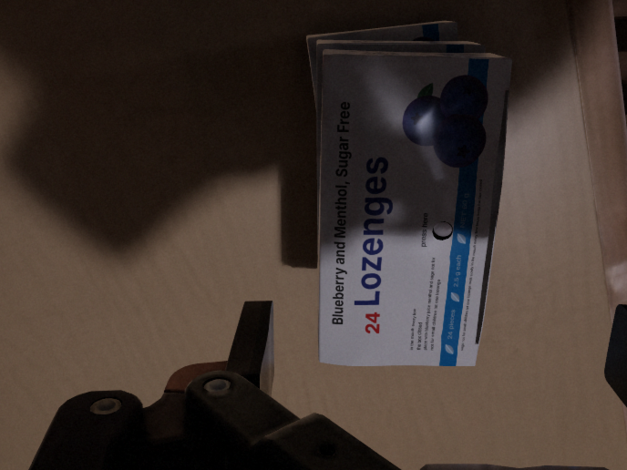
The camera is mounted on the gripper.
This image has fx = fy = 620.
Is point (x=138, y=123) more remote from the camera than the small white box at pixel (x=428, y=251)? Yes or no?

yes

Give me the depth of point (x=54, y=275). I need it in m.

0.336m

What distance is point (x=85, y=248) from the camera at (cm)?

33.1cm

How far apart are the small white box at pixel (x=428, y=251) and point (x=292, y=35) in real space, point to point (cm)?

12.9cm

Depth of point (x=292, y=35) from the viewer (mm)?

293mm

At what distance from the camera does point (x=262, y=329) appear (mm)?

138mm

